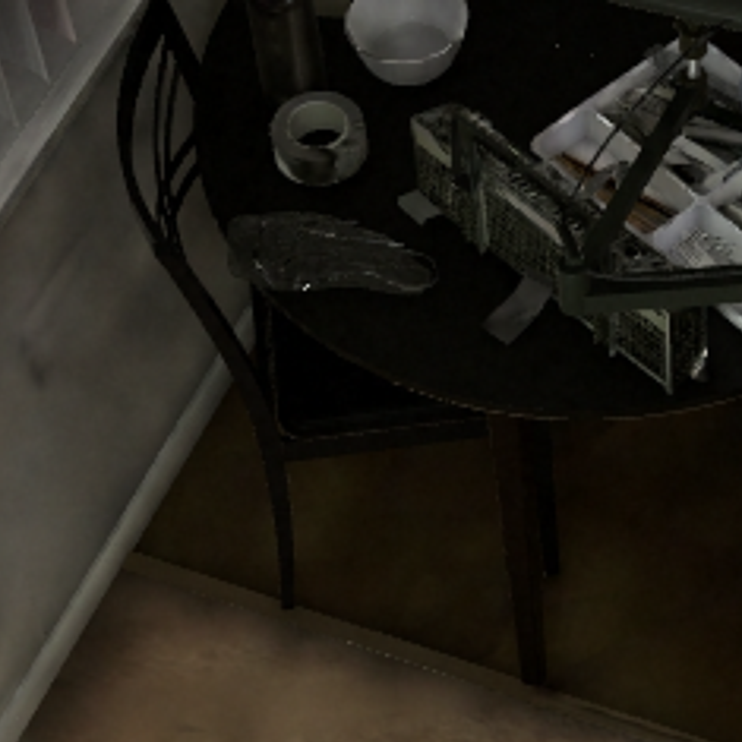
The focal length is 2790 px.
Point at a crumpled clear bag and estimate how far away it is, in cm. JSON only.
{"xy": [269, 247], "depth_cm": 350.3}
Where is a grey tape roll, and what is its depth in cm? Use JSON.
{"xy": [323, 159], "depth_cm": 356.2}
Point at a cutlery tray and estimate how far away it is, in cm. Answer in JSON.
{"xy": [696, 203], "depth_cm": 348.9}
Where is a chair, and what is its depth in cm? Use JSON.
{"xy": [317, 408], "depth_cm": 374.0}
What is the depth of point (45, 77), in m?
3.53
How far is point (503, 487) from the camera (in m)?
3.60
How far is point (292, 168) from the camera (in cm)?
359.0
